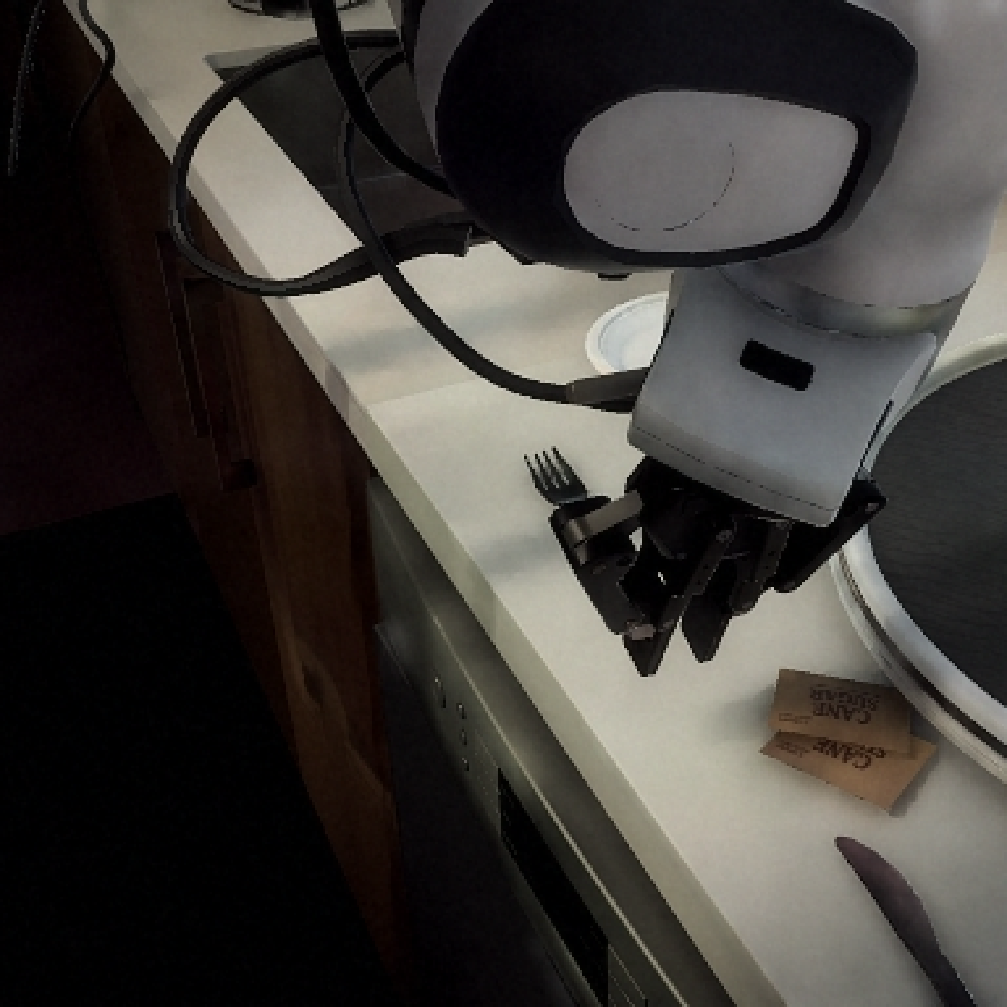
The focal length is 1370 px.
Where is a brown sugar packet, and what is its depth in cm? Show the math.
Position in the image: (809, 693)
Opposite edges: (774, 697), (909, 722)
Span in the image = sqrt((909 - 774)^2 + (722 - 697)^2) = 137 px
Real span ≈ 6.0 cm
Distance from the camera = focal length * real span / span in the image = 1370 * 6.0 / 137 = 60.0 cm
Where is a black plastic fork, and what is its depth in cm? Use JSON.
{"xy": [578, 483], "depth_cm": 75.0}
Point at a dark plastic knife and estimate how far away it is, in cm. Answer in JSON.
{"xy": [885, 892], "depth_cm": 52.5}
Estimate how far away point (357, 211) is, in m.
0.440
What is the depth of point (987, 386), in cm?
79.9
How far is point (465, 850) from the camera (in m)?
0.838
